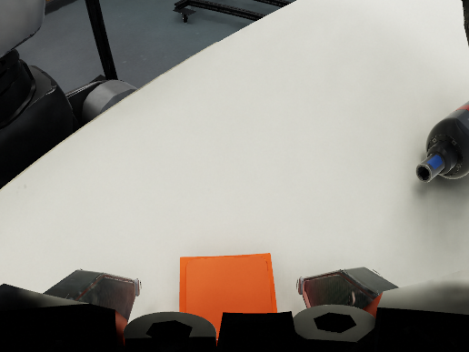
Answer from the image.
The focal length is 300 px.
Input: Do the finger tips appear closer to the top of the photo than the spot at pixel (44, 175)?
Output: No.
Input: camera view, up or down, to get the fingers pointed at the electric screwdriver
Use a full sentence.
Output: For the jaws to point directly at the electric screwdriver, the camera frame direction is up.
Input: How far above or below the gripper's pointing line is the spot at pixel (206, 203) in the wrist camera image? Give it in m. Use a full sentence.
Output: The vertical component of the spot at pixel (206, 203)'s offset from the gripper axis, in the wrist image, is 0.024 m up.
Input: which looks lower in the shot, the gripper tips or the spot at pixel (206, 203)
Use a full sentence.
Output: In the shot, the gripper tips appear lower than the spot at pixel (206, 203).
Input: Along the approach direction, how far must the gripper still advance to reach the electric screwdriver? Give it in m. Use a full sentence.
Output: Only counting the approach direction, the electric screwdriver is forward of the fingertip plane by 0.026 m.
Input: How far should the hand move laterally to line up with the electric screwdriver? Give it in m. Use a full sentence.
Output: Seen from the wrist camera, the electric screwdriver is offset from the fingertips by 0.124 m to the right.
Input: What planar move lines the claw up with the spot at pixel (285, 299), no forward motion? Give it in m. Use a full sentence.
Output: Before approaching the spot at pixel (285, 299), the arm must first move 0.026 m to the right and 0.012 m down.
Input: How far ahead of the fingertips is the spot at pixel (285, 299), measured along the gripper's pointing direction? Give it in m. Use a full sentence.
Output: In the pointing direction, the distance still to close between the jaws and the spot at pixel (285, 299) is 0.015 m.
